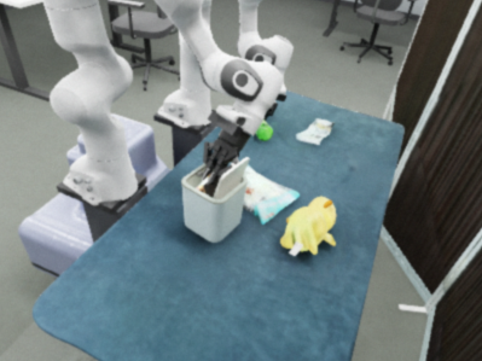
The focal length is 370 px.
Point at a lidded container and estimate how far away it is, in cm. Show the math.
Pixel: (216, 226)
Edge pixels: (183, 203), (243, 198)
Apparent size = √((243 − 183)² + (203 − 198)²) = 60 px
True size ≈ 16.3 cm
Distance from the camera = focal length × true size / apparent size = 370 × 16.3 / 60 = 100.5 cm
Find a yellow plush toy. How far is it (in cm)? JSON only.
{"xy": [318, 215], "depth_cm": 100.8}
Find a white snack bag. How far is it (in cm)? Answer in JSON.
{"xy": [312, 137], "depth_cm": 148.3}
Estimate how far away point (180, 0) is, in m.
0.76
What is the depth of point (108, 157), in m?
1.01
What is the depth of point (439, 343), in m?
1.44
